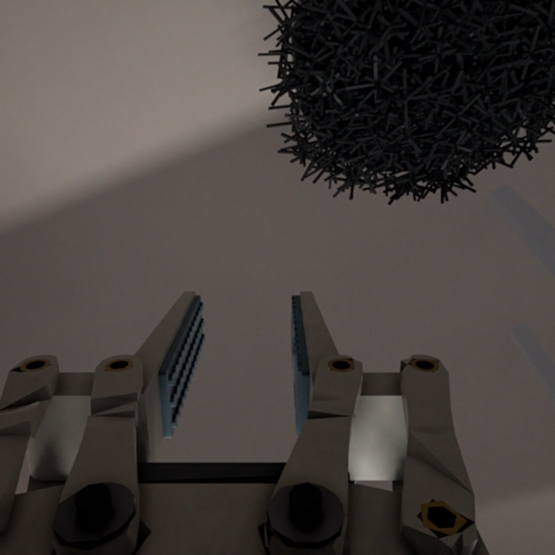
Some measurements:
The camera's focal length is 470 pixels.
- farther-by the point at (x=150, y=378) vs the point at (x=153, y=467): 1.1 inches
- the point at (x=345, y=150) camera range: 23.8 inches
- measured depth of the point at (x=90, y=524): 2.4 inches
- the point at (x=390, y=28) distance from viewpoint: 19.7 inches
